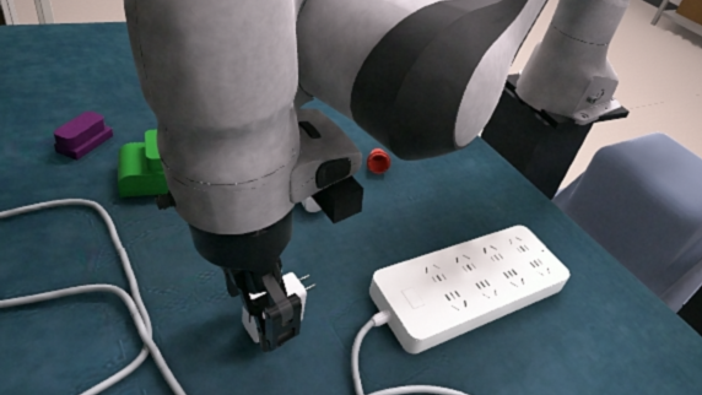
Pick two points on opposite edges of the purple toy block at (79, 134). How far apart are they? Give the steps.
Real span ≈ 4.3 cm
Edge pixels: (70, 120), (90, 150)
Span in the image = √((90 - 70)² + (150 - 120)²) = 36 px
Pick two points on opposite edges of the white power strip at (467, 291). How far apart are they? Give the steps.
Real span ≈ 9.4 cm
Edge pixels: (449, 247), (482, 325)
Span in the image = √((482 - 449)² + (325 - 247)²) = 85 px
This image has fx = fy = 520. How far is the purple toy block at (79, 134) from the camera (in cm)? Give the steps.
Depth = focal length · real span / span in the image = 520 · 4.3 / 36 = 62.1 cm
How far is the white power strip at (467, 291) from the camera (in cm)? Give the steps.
Depth = focal length · real span / span in the image = 520 · 9.4 / 85 = 57.5 cm
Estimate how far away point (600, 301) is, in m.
0.630
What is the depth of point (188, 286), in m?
0.524
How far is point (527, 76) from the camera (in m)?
0.982
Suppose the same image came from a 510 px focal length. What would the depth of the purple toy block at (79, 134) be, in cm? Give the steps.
Depth = focal length · real span / span in the image = 510 · 4.3 / 36 = 60.9 cm
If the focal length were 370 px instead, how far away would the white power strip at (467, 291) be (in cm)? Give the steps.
Depth = focal length · real span / span in the image = 370 · 9.4 / 85 = 40.9 cm
